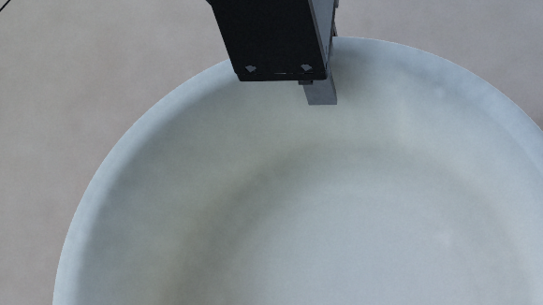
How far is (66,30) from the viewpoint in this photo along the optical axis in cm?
97.0

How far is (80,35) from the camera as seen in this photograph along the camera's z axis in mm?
966

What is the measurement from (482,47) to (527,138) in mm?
291

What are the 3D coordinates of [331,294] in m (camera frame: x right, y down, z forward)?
(0.037, 0.087, 0.720)

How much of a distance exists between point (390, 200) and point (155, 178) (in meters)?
0.150

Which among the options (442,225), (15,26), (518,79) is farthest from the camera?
(15,26)

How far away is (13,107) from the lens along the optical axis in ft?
3.140

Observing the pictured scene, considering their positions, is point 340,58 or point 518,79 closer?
point 340,58

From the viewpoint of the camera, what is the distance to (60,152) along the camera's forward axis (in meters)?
0.935

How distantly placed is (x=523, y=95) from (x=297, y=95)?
0.256 metres

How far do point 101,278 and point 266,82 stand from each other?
5.64 inches

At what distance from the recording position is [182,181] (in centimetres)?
69.7

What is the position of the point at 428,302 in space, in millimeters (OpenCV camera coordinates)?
(94, 90, 705)

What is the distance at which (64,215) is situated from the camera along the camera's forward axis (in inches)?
36.10

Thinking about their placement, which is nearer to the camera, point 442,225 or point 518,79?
point 442,225

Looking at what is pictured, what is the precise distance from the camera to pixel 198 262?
0.736 metres

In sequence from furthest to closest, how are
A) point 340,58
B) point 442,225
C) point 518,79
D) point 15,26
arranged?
point 15,26
point 518,79
point 442,225
point 340,58

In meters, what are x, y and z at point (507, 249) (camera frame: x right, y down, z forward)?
(0.140, 0.057, 0.692)

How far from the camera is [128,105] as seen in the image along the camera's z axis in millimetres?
936

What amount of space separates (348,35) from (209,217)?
0.246 metres

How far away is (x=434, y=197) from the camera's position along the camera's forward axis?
0.720m

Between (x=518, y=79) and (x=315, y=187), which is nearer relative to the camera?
(x=315, y=187)

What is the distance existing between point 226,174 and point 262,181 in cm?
3.0
